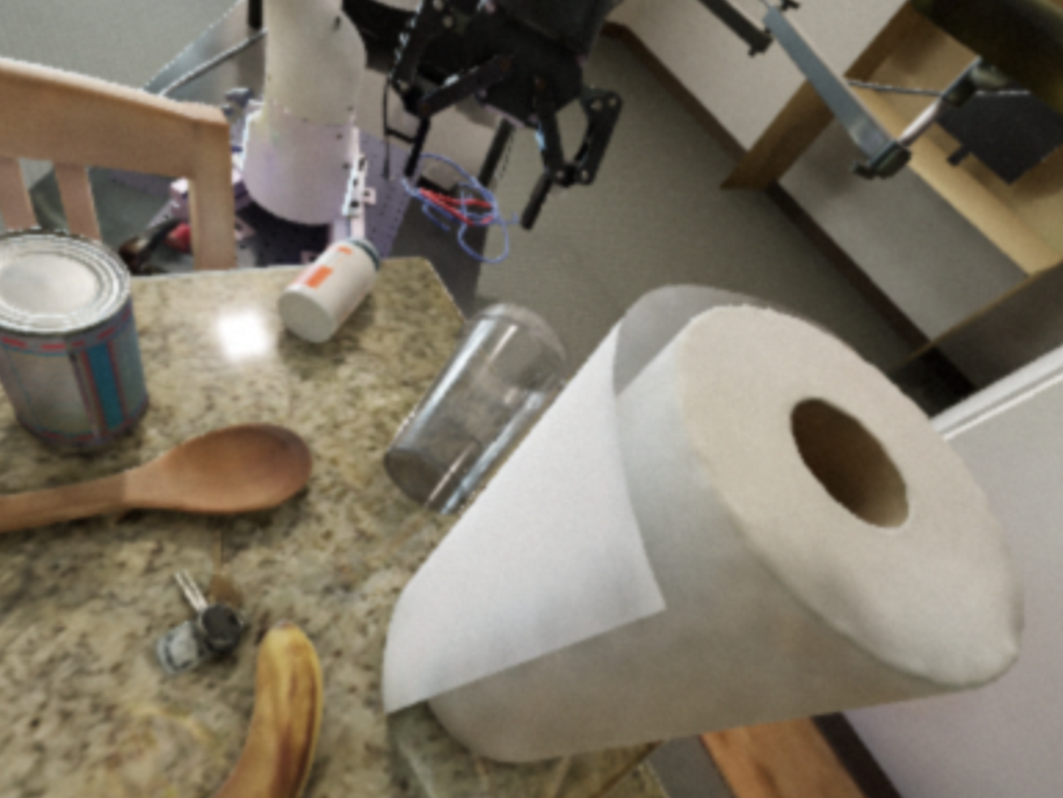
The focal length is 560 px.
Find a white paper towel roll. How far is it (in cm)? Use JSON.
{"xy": [686, 597], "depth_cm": 16.5}
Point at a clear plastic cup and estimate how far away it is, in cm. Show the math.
Pixel: (520, 365)
Endpoints: (402, 491), (544, 320)
Size in the image = sqrt((544 - 402)^2 + (491 - 320)^2) = 222 px
Physical size: about 17.4 cm
Distance from the camera = focal length * physical size / size in the image = 560 * 17.4 / 222 = 43.9 cm
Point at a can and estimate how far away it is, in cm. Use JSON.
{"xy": [89, 385], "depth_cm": 31.7}
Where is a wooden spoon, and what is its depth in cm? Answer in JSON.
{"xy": [283, 462], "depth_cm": 38.7}
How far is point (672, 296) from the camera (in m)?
0.206
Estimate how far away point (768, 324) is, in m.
0.211
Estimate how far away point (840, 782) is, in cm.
157.4
